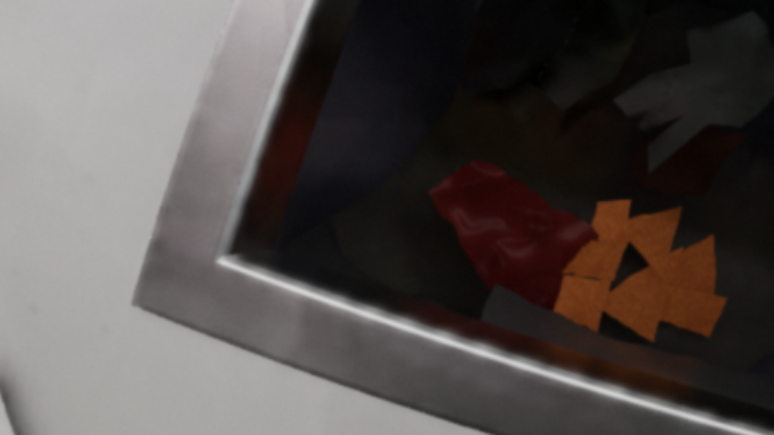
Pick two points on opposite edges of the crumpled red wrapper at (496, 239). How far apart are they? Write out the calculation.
Real size ≈ 6.1 cm
Edges: (477, 270), (529, 188)
Size in pixels = √((529 − 477)² + (270 − 188)²) = 97 px
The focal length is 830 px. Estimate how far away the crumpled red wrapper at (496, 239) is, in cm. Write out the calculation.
Distance from the camera = focal length × real size ÷ size in pixels = 830 × 6.1 ÷ 97 = 52.2 cm
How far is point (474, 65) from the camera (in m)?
0.56
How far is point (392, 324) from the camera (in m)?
0.18
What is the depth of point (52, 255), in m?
0.18
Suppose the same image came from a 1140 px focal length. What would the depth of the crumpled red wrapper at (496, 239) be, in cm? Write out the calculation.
Distance from the camera = focal length × real size ÷ size in pixels = 1140 × 6.1 ÷ 97 = 71.7 cm
